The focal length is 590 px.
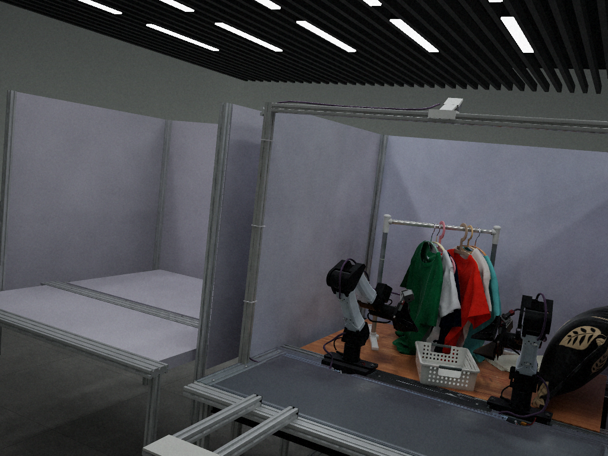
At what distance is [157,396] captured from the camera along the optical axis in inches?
79.31

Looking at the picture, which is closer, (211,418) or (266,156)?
(211,418)

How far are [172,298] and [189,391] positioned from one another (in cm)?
116.9

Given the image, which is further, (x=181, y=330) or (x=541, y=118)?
(x=181, y=330)

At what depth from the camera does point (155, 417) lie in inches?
79.60

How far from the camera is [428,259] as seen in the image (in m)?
2.55

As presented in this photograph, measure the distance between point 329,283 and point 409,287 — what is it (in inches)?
28.37

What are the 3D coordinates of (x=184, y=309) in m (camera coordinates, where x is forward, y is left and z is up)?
(2.796, 0.562, -0.383)

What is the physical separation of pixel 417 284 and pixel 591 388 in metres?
0.79

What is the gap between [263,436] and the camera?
154.9 cm

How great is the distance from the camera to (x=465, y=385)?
82.79 inches

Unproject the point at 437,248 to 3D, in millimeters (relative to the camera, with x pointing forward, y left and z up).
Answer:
(2595, -584, -90)

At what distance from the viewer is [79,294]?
284.7 centimetres

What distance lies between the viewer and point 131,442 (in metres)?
3.02

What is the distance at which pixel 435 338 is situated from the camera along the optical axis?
2433 millimetres

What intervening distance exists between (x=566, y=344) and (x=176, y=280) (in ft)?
7.02

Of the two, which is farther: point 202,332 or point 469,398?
point 202,332
